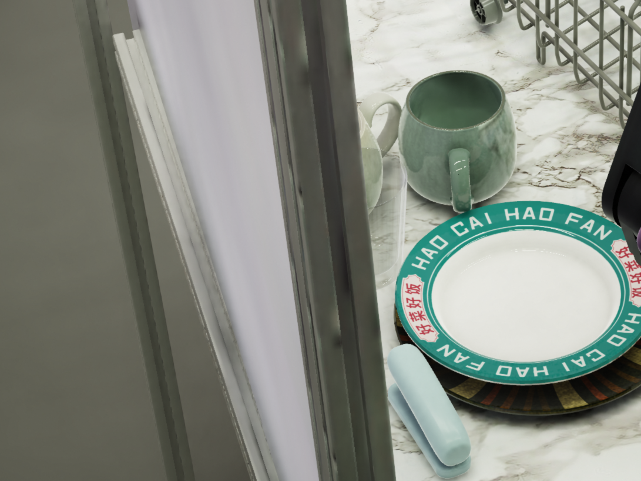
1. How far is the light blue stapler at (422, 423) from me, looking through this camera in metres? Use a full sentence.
From the viewpoint of this photo, the light blue stapler at (422, 423) is 2.13 metres away.
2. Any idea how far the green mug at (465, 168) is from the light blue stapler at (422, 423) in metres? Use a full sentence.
The green mug at (465, 168) and the light blue stapler at (422, 423) sit about 0.25 metres from each other.
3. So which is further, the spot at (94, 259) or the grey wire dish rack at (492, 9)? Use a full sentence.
Of the two, the spot at (94, 259) and the grey wire dish rack at (492, 9), the farther is the spot at (94, 259).
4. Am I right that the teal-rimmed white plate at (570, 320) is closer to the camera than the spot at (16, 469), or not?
Yes
